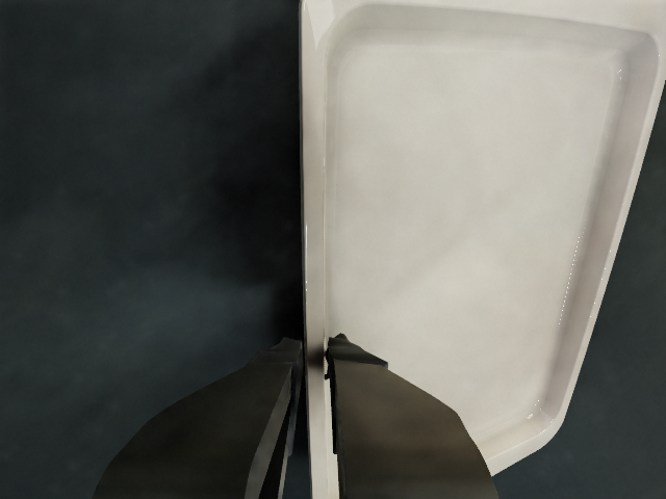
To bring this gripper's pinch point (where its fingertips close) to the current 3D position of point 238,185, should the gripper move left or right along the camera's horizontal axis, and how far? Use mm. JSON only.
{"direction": "left", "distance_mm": 27}

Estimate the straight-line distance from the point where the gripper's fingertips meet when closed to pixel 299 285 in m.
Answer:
0.032

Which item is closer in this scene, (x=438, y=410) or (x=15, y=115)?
(x=438, y=410)

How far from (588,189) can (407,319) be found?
0.331ft

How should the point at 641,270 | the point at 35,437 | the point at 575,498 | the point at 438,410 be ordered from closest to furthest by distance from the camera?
the point at 438,410 → the point at 35,437 → the point at 641,270 → the point at 575,498

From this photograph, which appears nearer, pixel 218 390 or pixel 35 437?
pixel 218 390

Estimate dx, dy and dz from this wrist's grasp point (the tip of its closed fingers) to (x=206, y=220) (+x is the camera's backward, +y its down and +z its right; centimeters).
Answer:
(-0.6, -4.3, -3.9)

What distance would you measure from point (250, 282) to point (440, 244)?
0.074m

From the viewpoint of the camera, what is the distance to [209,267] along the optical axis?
144 millimetres

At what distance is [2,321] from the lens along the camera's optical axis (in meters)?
0.132

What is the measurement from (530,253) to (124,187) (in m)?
0.159

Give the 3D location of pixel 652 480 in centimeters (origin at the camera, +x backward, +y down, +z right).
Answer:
(-30.2, 18.0, 24.9)

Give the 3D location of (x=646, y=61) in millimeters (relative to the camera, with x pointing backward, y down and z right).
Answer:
(-146, -71, 118)

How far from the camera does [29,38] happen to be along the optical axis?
0.106 m

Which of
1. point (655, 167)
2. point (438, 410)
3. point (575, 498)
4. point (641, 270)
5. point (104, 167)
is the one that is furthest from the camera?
point (575, 498)

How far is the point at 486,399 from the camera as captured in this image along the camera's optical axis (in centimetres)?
19.1

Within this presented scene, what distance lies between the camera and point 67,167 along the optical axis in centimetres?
12.0

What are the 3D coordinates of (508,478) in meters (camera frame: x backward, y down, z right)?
(-0.248, 0.147, 0.112)

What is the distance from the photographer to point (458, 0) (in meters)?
0.104

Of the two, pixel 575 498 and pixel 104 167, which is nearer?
pixel 104 167

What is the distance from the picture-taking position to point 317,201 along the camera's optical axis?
0.346 ft

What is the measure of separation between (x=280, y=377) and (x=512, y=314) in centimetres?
12.7

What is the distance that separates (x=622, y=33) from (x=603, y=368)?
0.185 meters

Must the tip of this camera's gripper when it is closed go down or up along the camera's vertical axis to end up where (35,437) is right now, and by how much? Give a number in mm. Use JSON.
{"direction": "down", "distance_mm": 40}

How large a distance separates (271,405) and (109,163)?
96mm

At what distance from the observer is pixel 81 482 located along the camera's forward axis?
165 millimetres

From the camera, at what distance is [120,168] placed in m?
0.124
